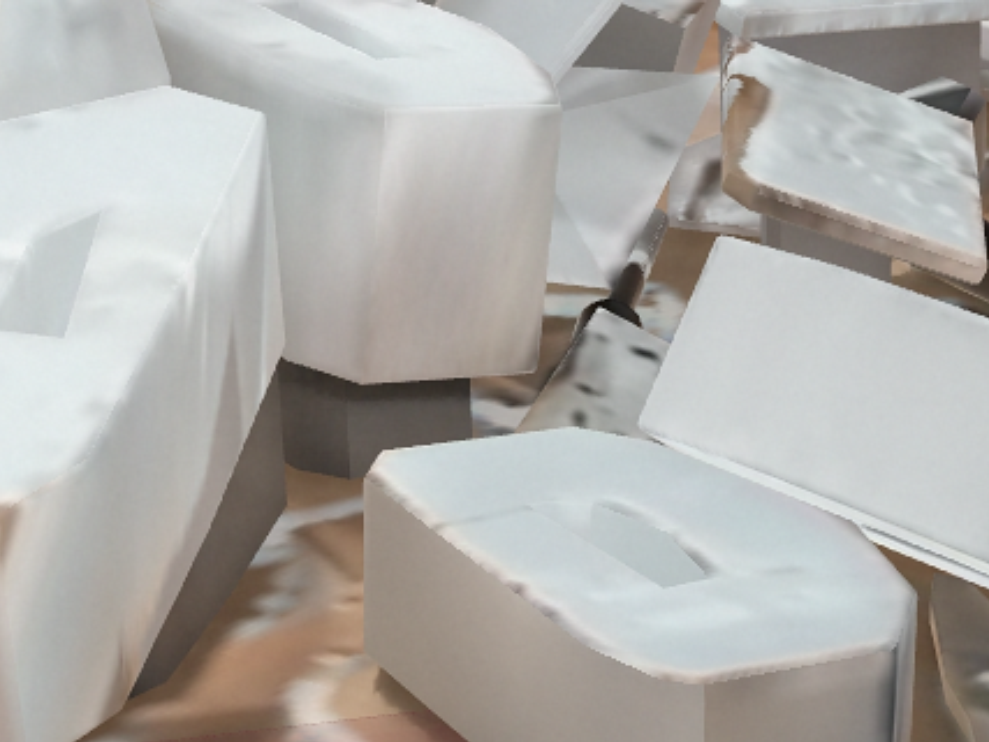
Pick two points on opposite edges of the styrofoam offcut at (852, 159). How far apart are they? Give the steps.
Physical size ≈ 3.6 cm
Edges: (722, 116), (981, 202)
Size in pixels = √((981 - 722)² + (202 - 116)²) = 273 px
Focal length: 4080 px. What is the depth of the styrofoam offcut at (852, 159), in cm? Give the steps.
Depth = focal length × physical size / size in pixels = 4080 × 3.6 / 273 = 53.8 cm
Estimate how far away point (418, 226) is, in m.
0.479
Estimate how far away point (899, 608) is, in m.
0.405
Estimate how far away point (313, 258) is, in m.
0.481
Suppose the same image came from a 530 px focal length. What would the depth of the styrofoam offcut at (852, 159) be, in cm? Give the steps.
Depth = focal length × physical size / size in pixels = 530 × 3.6 / 273 = 7.0 cm
